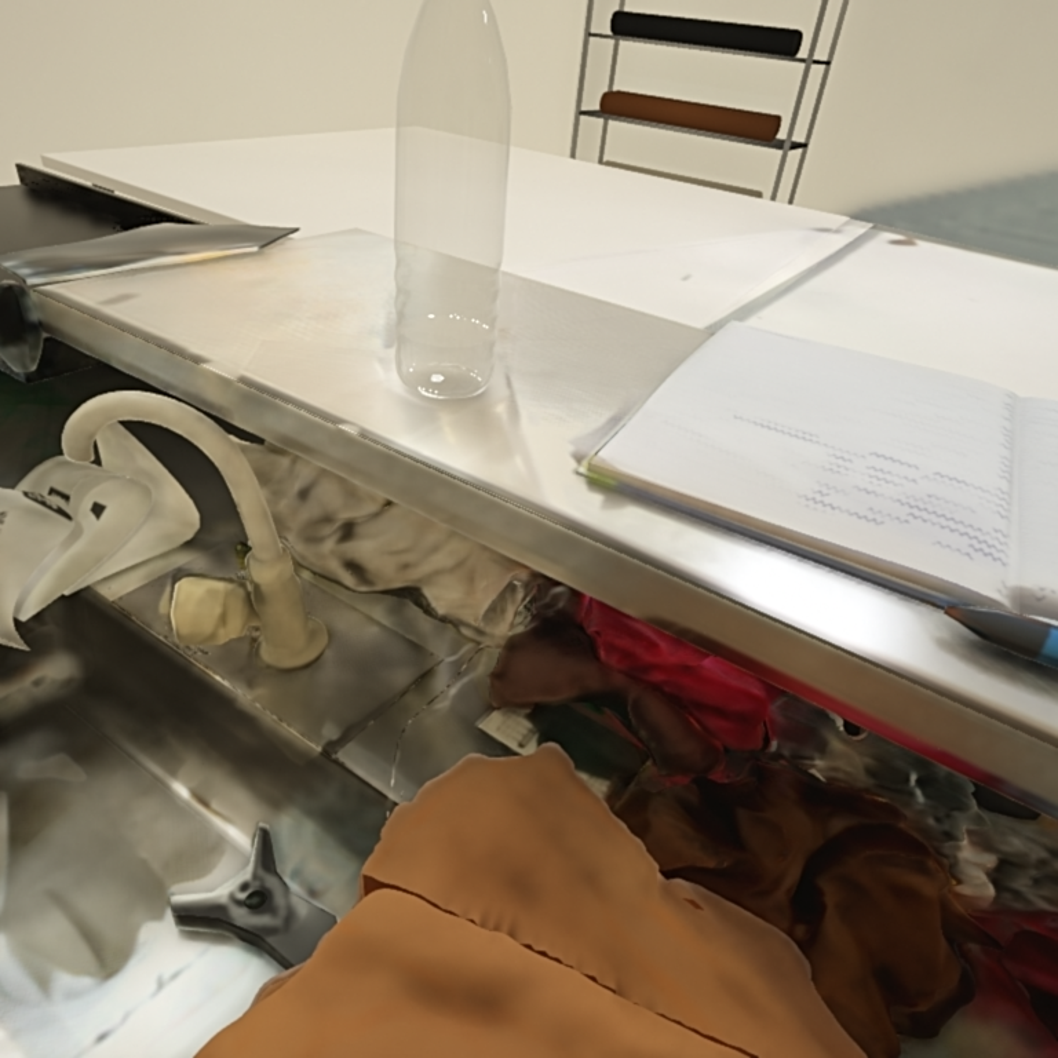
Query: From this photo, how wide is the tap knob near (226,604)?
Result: approx. 0.056 m
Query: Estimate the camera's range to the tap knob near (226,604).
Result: approx. 0.515 m
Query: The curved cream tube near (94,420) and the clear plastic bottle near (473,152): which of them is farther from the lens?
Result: the curved cream tube
